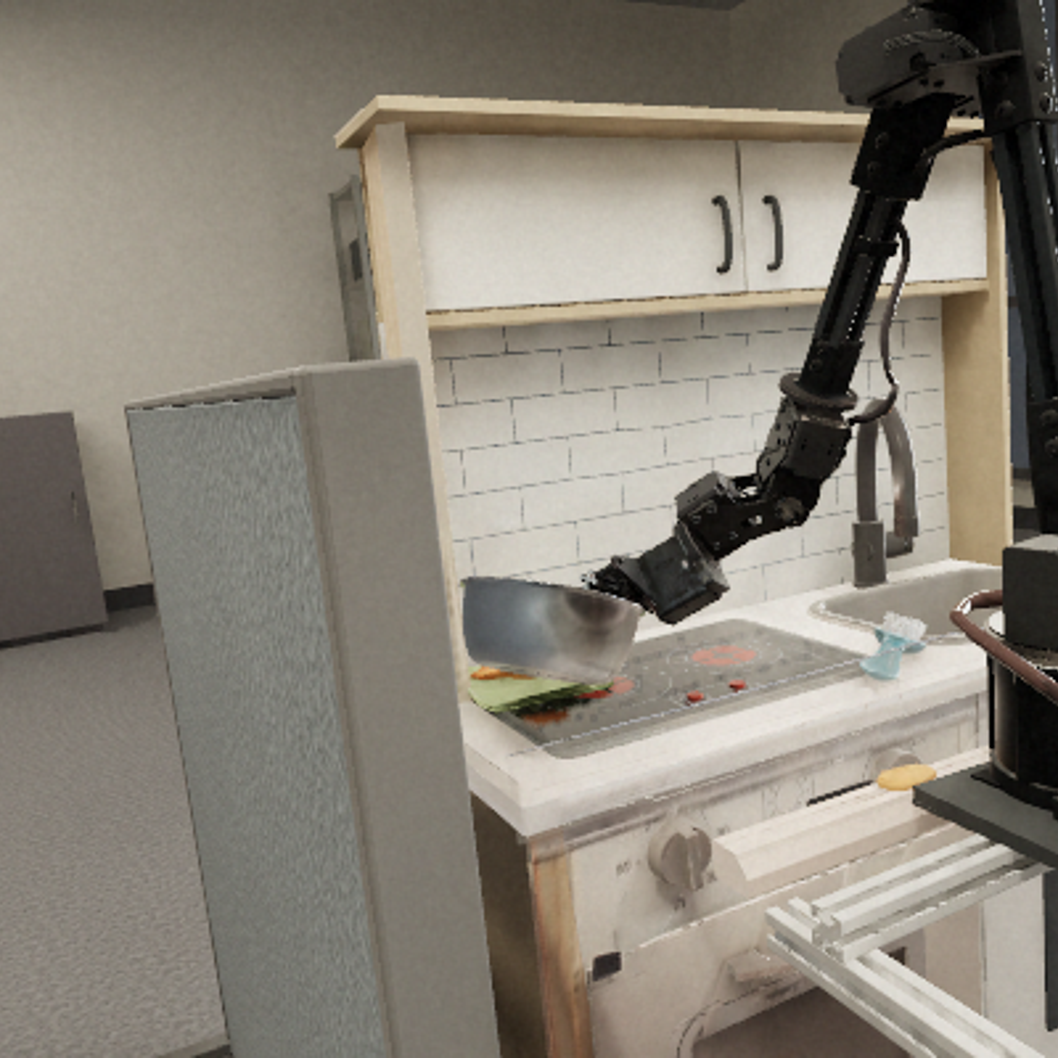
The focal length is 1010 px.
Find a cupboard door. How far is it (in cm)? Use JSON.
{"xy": [480, 204], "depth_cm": 75.1}
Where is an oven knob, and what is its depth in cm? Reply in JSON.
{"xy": [673, 842], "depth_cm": 61.7}
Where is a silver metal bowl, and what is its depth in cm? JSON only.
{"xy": [527, 641], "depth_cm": 59.4}
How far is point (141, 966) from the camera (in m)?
1.622
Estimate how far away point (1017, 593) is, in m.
0.474
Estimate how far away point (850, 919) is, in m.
0.429
